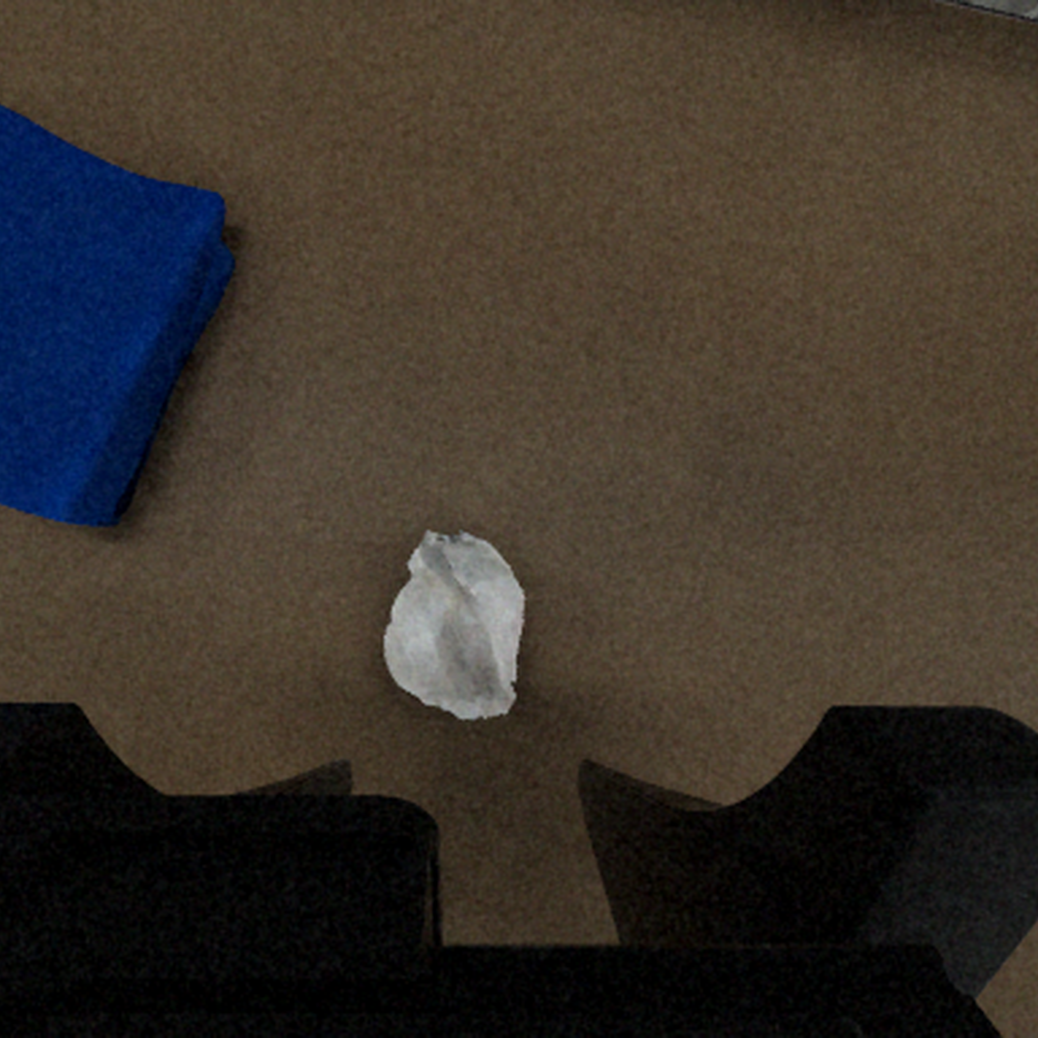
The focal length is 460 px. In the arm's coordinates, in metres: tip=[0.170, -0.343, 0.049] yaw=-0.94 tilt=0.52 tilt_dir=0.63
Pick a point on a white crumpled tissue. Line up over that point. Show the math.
White crumpled tissue: at (431, 633)
Spot straight below the gripper: (466, 704)
Error right in the image: about -0.016 m
Error up in the image: about 0.037 m
Image right, in the arm's axes = (cos(yaw), sin(yaw)) = (cos(-0.94), sin(-0.94)) = (0.590, -0.808)
Image up, in the arm's axes = (-sin(yaw), cos(yaw)) = (0.808, 0.590)
Move = error right * image right + error up * image up = -0.016 * (0.590, -0.808) + 0.037 * (0.808, 0.590) = (0.020, 0.035) m
Target = tip + move = (0.170, -0.343) + (0.020, 0.035) = (0.190, -0.308) m
Length of the move = sqrt(0.020^2 + 0.035^2) = 0.040 m
Lined up before moving (within 0.02 m)? 0.040 >= 0.02, so no
